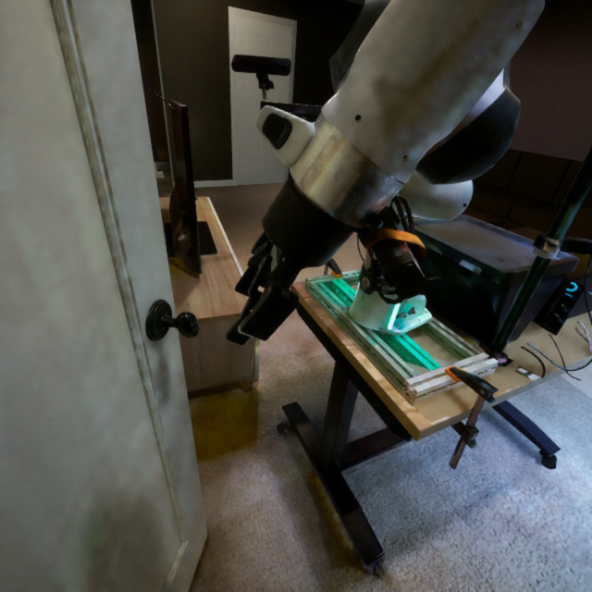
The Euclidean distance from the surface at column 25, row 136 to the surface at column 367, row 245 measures 32 cm.
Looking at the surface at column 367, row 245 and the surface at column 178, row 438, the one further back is the surface at column 178, row 438.
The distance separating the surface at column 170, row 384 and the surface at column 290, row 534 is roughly 80 cm.
